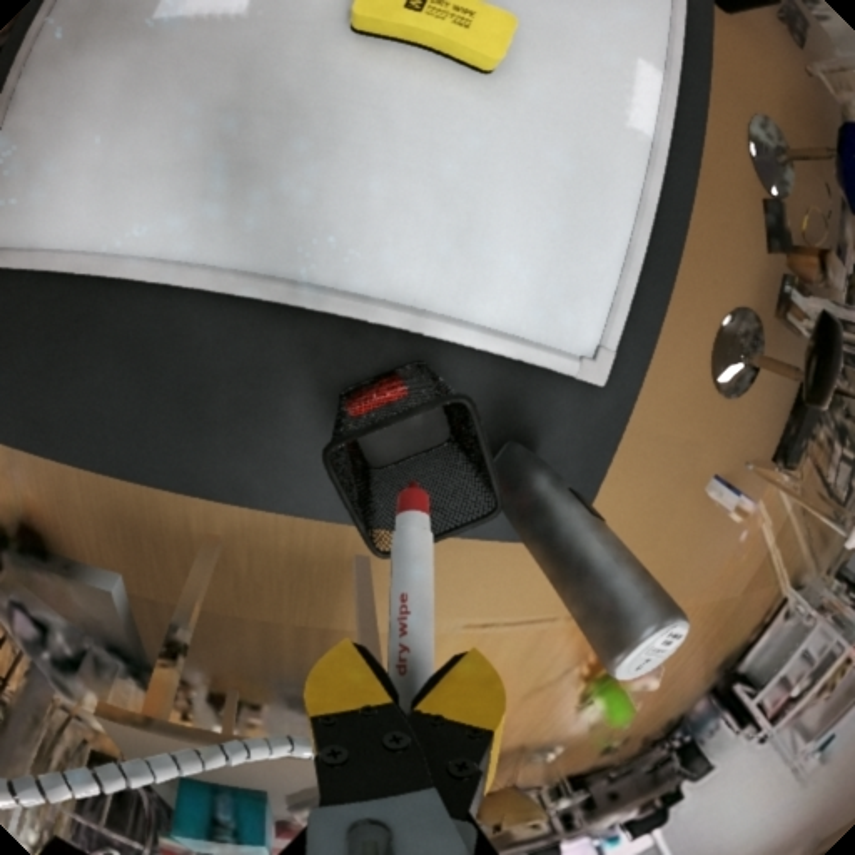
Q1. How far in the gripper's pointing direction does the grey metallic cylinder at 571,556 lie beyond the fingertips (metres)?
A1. Still 0.082m.

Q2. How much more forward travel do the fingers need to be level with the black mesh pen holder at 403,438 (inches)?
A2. Approximately 7.4in.

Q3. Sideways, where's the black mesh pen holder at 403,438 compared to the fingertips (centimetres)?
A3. For the black mesh pen holder at 403,438: 1.3cm left.

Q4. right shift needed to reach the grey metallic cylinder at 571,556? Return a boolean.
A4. True

